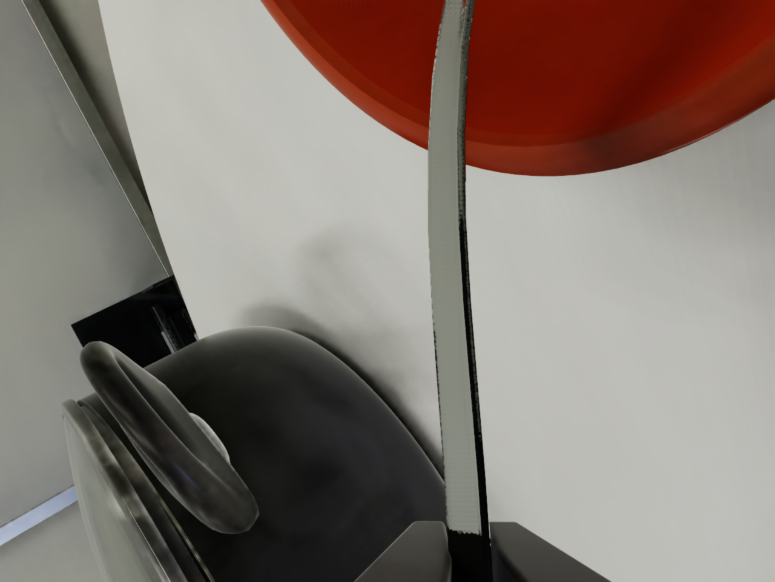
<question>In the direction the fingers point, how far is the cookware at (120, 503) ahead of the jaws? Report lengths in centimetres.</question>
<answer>17 cm.</answer>
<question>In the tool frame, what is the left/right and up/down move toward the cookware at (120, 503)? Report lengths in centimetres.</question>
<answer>11 cm to the left, 7 cm down.</answer>
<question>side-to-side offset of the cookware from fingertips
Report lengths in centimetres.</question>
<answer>11 cm to the left.</answer>
